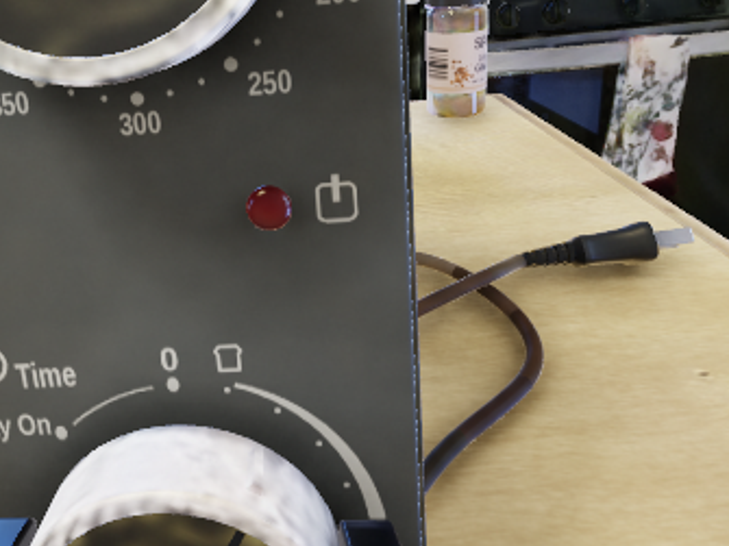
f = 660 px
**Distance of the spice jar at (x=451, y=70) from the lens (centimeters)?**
Its depth is about 48.6 cm.

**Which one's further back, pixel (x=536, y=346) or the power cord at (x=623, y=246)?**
The power cord at (x=623, y=246), I'd say.

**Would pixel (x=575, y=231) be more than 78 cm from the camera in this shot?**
no

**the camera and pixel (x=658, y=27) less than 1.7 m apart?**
yes

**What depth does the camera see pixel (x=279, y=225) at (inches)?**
Looks like 3.3 in.

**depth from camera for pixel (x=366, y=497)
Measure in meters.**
About 0.100 m from the camera.

